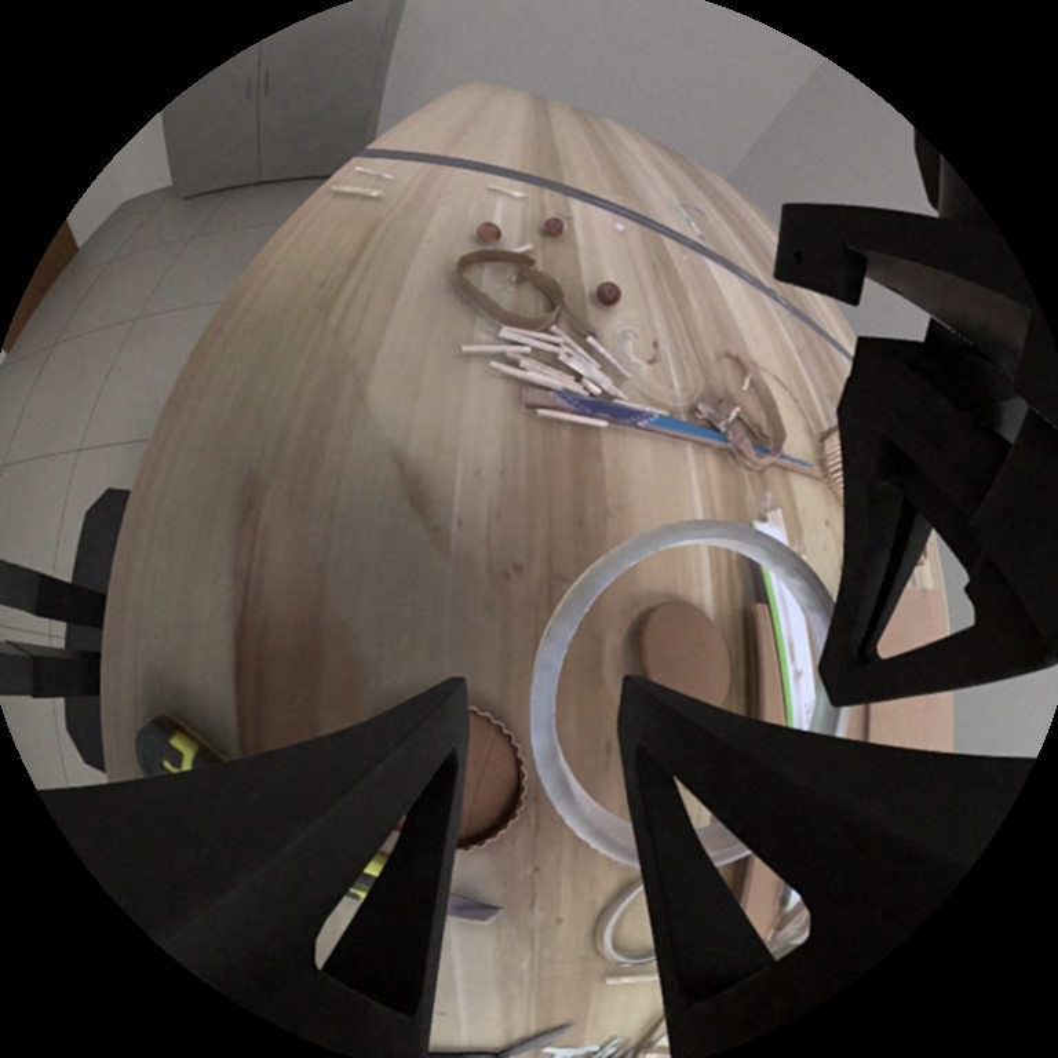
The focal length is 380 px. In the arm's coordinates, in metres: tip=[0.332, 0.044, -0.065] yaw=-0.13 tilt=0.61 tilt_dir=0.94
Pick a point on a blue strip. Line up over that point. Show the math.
Blue strip: at (537, 396)
Going straight down, the gripper lands at: (537, 701)
Offset right in the image ~ 0.040 m
Offset up in the image ~ 0.168 m
Image right, in the arm's axes = (cos(yaw), sin(yaw)) = (cos(-0.13), sin(-0.13)) = (0.992, -0.130)
Image up, in the arm's axes = (-sin(yaw), cos(yaw)) = (0.130, 0.992)
Move = offset right * image right + offset up * image up = 0.040 * (0.992, -0.130) + 0.168 * (0.130, 0.992) = (0.062, 0.161) m
New position = tip + move = (0.332, 0.044) + (0.062, 0.161) = (0.394, 0.205) m
Distance to move = sqrt(0.062**2 + 0.161**2) = 0.173 m
Lined up before moving (within 0.02 m)? 0.173 >= 0.02, so no
